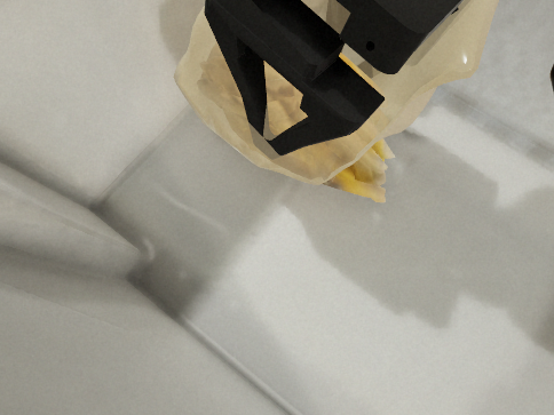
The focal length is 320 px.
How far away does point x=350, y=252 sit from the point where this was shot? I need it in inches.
7.9 inches.
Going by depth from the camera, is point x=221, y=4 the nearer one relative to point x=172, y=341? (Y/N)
Y.
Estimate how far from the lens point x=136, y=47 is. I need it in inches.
6.9 inches.
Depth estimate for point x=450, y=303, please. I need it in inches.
7.5 inches.
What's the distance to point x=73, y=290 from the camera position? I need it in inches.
4.7 inches.
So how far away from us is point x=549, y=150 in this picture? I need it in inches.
8.7 inches.
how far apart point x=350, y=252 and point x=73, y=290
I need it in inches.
5.8 inches.
